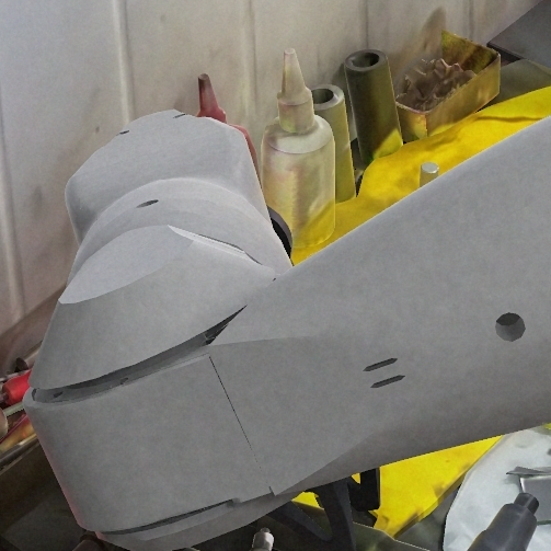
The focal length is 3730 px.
Prompt: Find the real distance, not the image one, between the spot at (359, 59) and the spot at (277, 422).
[A] 1.33 m
[B] 2.03 m
[C] 0.87 m
Response: [C]

Prompt: How far is the spot at (413, 467) to the spot at (536, 295)?
[A] 0.70 m
[B] 0.49 m
Response: [A]

Prompt: What is the distance between the camera and the spot at (492, 184)?
[A] 0.79 m
[B] 1.38 m
Response: [B]

Prompt: Can you tell how far the spot at (413, 467) is from the camera?
[A] 2.06 m
[B] 0.44 m
[C] 0.96 m
[D] 0.21 m
Response: [A]

